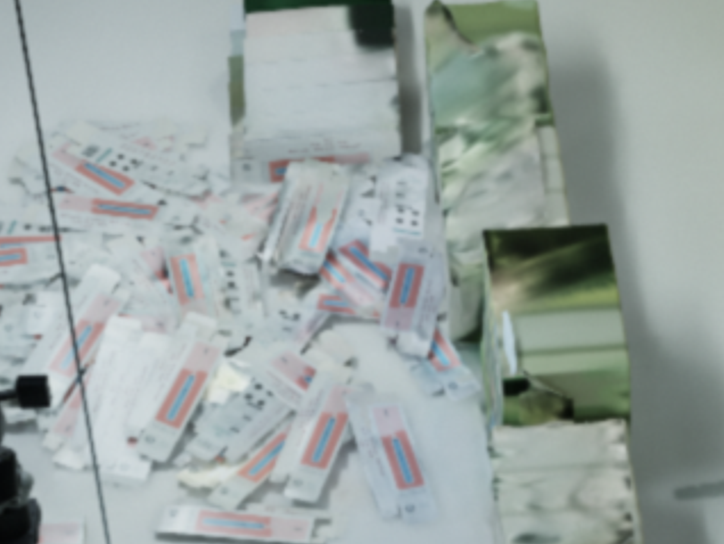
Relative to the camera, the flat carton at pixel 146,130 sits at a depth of 4.65 meters.
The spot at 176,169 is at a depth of 4.58 meters.
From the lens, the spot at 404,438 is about 4.13 meters away.
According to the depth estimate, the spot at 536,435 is 3.92 meters from the camera.
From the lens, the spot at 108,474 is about 4.12 meters away.
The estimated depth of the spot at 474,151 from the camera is 4.36 meters.
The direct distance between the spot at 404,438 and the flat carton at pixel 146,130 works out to 0.78 meters.
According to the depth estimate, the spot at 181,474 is 4.11 meters from the camera.
